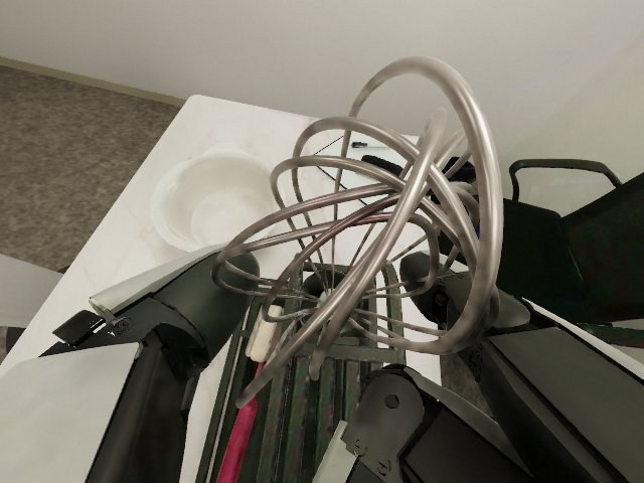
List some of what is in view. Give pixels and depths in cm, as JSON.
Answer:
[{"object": "whisk", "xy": [490, 232], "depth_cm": 1.7}, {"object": "pink-handled brush", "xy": [234, 447], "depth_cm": 24.8}]

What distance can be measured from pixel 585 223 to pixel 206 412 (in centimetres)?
127.1

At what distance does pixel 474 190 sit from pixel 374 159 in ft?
4.542

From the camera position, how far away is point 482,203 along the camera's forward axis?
0.67 inches

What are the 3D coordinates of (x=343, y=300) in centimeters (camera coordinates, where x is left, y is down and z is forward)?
(-0.2, 0.6, 2.3)

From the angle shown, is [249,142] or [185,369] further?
[249,142]

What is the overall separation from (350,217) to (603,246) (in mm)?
1178

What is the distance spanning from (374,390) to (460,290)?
3.9cm

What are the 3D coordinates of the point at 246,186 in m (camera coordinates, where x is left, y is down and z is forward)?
(0.160, -0.116, 0.466)

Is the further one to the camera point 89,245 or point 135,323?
point 89,245

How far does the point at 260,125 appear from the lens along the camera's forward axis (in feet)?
2.090

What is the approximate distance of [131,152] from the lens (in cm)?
142.4

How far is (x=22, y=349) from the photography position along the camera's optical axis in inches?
13.99

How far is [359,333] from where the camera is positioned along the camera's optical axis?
27.0 cm

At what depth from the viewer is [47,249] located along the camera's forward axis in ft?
3.641

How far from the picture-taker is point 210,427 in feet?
0.892

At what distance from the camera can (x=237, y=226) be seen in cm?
48.3

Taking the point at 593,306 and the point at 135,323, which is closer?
the point at 135,323
